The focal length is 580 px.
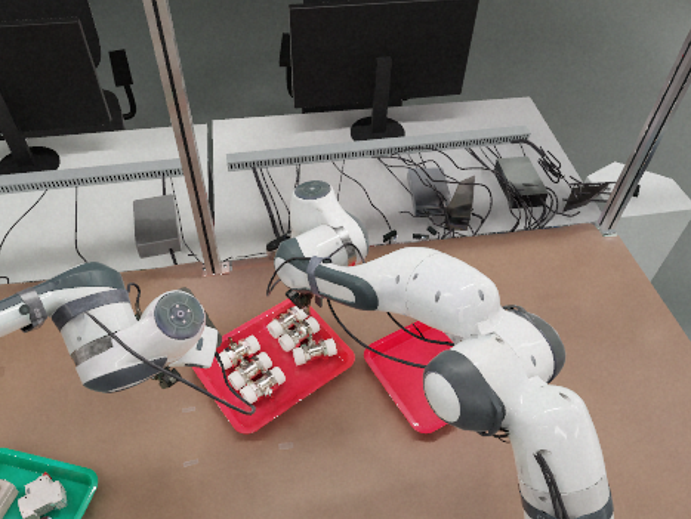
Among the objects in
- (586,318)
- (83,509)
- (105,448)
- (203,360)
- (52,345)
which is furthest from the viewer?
(586,318)

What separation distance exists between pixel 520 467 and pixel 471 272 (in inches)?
10.29

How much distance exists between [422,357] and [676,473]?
606mm

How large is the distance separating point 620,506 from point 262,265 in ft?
3.436

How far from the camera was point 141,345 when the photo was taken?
76.8 centimetres

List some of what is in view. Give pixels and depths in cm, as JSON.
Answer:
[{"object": "white circuit breaker", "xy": [37, 499], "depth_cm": 116.9}, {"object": "pipe fitting", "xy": [244, 377], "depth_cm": 135.5}]

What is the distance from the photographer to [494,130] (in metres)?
2.064

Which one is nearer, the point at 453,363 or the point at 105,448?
the point at 453,363

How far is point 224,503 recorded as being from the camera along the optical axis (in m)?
1.208

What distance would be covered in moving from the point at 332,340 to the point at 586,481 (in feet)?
2.598

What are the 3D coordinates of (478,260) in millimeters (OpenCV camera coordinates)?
(388, 4, 1680)

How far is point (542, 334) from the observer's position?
805mm

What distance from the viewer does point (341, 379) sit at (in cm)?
141.0

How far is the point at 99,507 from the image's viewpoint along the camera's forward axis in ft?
3.925

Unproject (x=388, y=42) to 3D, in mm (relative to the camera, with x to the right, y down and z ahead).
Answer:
(138, -700, 1847)

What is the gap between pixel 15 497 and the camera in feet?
3.941

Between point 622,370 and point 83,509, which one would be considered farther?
point 622,370

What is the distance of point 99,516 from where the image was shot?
1185 mm
